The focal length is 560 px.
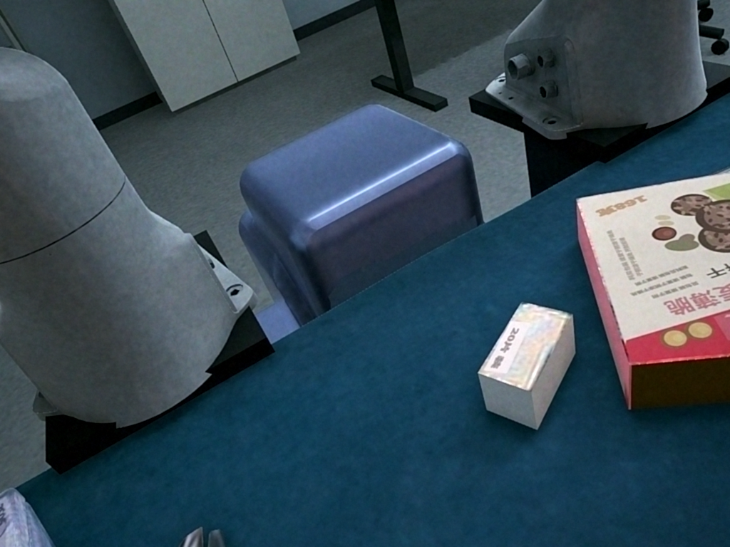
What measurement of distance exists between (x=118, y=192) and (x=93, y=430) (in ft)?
0.556

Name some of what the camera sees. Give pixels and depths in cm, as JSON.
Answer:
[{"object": "small white box", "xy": [537, 352], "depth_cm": 31.5}]

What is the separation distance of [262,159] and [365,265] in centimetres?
19.3

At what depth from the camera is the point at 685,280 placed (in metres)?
0.321

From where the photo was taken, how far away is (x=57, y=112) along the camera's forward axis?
31.6 cm

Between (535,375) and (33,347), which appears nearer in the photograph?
(535,375)

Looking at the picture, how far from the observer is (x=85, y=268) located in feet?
1.124

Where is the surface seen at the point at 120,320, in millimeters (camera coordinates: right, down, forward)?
(-159, 31, 366)

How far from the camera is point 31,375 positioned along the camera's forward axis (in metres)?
0.396

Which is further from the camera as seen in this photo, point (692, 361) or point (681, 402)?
point (681, 402)

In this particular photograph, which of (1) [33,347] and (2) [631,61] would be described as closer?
(1) [33,347]

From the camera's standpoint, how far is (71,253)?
335 mm

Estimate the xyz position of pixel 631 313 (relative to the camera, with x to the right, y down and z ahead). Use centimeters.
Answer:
(14.9, 2.2, 31.3)

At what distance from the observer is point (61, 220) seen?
32.5 cm

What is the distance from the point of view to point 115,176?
1.176ft

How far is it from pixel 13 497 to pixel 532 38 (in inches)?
21.67

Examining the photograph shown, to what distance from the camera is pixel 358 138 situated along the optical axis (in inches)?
24.00
